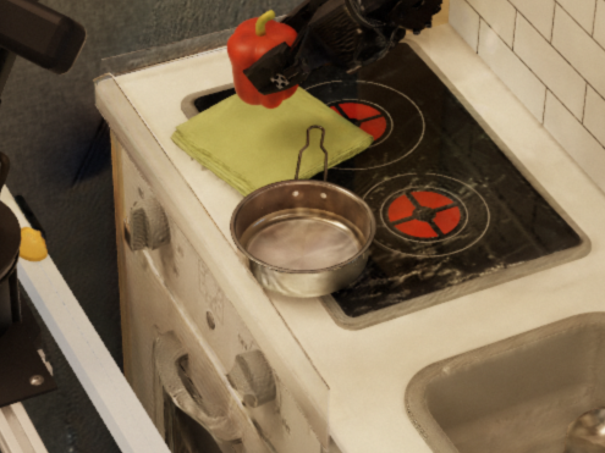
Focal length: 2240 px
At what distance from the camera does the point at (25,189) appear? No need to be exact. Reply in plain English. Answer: Looks like 6 feet.
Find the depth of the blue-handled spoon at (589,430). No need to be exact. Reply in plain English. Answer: Roughly 5 feet from the viewpoint.
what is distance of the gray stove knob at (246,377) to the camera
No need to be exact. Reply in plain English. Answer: 5 feet or so.
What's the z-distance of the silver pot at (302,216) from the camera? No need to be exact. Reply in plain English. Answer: Depth: 5 feet.
